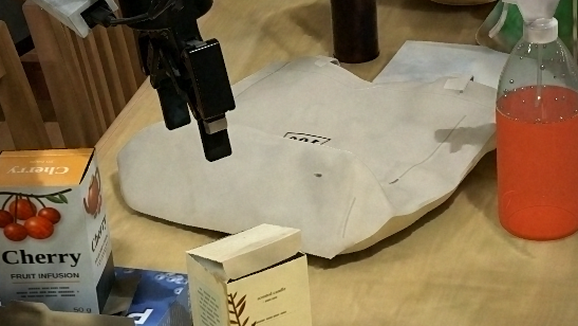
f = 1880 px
As for the dark brown cylindrical container located at column 356, row 48 and the spray bottle located at column 555, row 78, the farther away is the dark brown cylindrical container.
As for the white box located at column 41, row 250 and the surface at column 111, row 77, the farther away is the surface at column 111, row 77.
As for the surface at column 86, row 195 and the surface at column 197, row 148, the farther away is the surface at column 197, row 148.
The distance between the lens and the surface at column 164, row 74 is one hundred fifty-eight centimetres.
The distance from the camera to the surface at column 279, row 229 is one hundred fifty-nine centimetres.
Measured from the camera, the surface at column 541, row 290 is one hundred seventy-one centimetres away.
